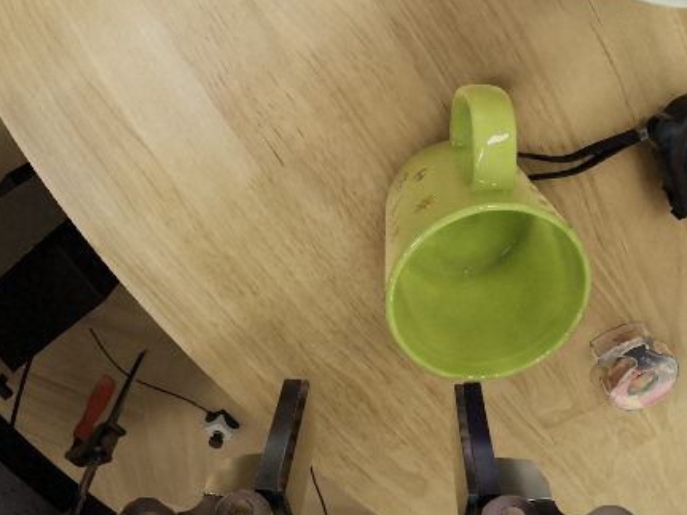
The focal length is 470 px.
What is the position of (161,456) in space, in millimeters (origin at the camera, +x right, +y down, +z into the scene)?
(-657, 713, 1505)

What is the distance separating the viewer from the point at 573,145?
23.7 centimetres

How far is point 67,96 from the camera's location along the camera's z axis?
24.6 cm

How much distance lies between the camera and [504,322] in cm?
22.4

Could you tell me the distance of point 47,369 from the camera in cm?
135.8

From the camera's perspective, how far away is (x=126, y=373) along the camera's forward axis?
1304 millimetres

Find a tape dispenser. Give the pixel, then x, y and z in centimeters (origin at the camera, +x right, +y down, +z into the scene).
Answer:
(662,367), at (23.5, 8.9, 29.0)

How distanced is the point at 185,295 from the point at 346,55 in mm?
187

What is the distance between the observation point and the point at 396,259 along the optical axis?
17.7 cm

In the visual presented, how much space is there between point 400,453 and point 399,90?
0.287m

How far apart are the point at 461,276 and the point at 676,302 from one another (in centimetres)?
17.5

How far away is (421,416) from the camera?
34.6 cm

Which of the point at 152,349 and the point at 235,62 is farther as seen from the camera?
the point at 152,349

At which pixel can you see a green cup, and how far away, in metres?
(445, 292), 0.258 metres

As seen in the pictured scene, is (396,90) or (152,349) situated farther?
(152,349)

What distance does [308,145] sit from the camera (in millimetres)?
251

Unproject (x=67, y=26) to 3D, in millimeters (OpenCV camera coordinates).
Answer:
(-169, -131, 225)

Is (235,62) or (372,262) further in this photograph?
(372,262)

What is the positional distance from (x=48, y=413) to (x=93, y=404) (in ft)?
4.459
